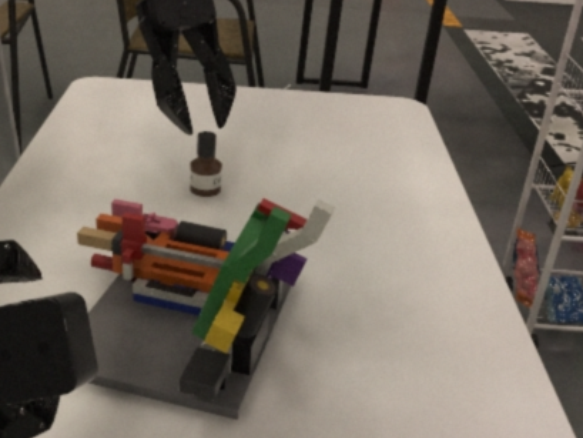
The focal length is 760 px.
more remote of the green angular plate at pixel (247, 254) and the blue rectangular block at pixel (140, 296): The blue rectangular block
closer to camera (the small brown bottle at pixel (204, 139) vs the spot at pixel (535, 214)): The small brown bottle at pixel (204, 139)
z offset the spot at pixel (29, 180) from the spot at pixel (148, 380): 0.313 meters
the spot at pixel (491, 340) depth estimate: 0.748 meters
foreground pick, the spot at pixel (235, 204) vs the spot at pixel (258, 281): The spot at pixel (258, 281)
estimated 3D distance, the green angular plate at pixel (247, 254) to the blue rectangular block at pixel (140, 296): 0.214 meters
the spot at pixel (83, 216) depth (from camera): 0.888 meters
point-to-point distance the spot at pixel (535, 214)–the small brown bottle at pixel (204, 139): 1.977 meters
